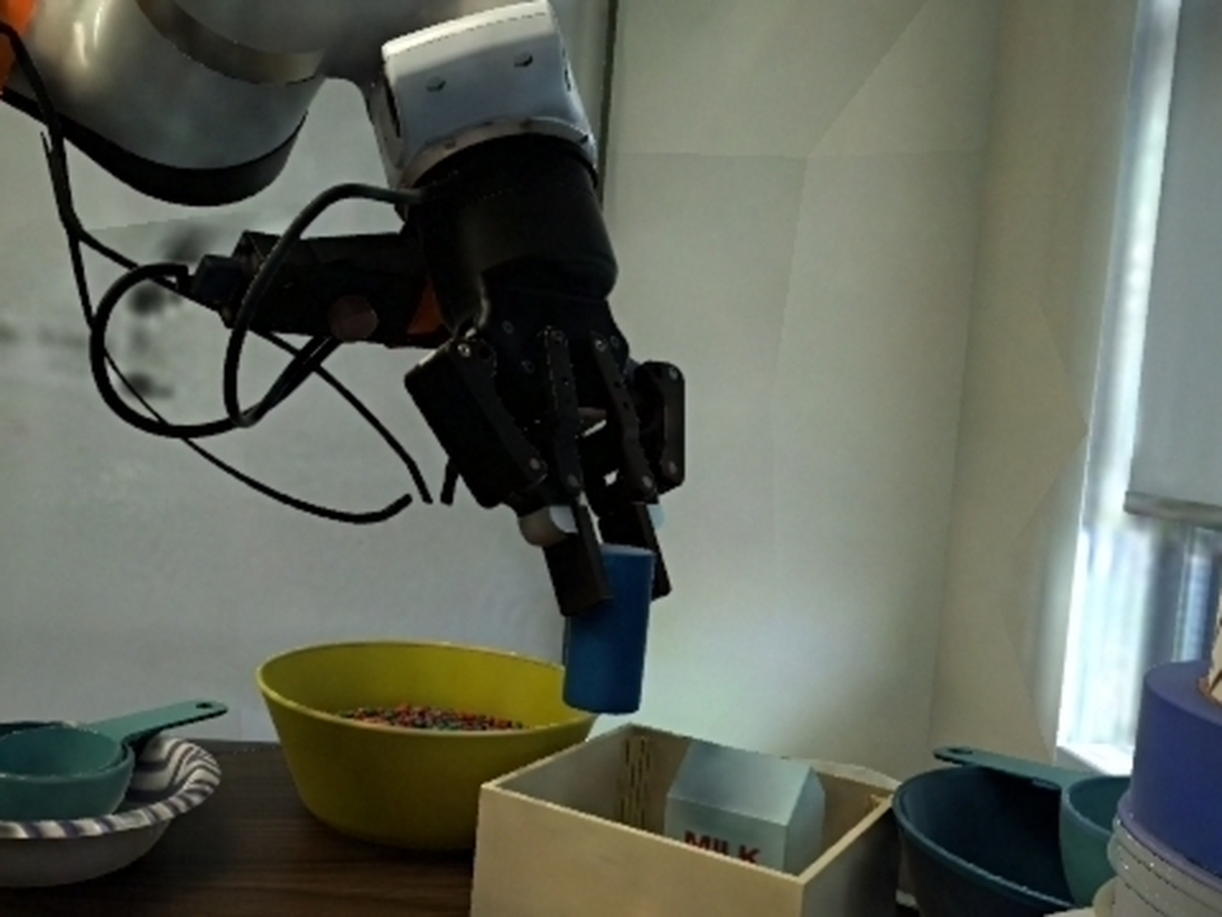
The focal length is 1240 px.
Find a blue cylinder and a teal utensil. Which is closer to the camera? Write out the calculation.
Blue cylinder: pixel (594, 658), depth ≈ 45.3 cm
Teal utensil: pixel (49, 752), depth ≈ 58.3 cm
Comparison: 45.3 < 58.3
Answer: blue cylinder
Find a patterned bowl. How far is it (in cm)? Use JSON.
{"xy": [98, 852], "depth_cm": 50.2}
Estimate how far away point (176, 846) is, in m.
0.56
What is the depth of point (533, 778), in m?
0.52
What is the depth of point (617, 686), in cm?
45.3
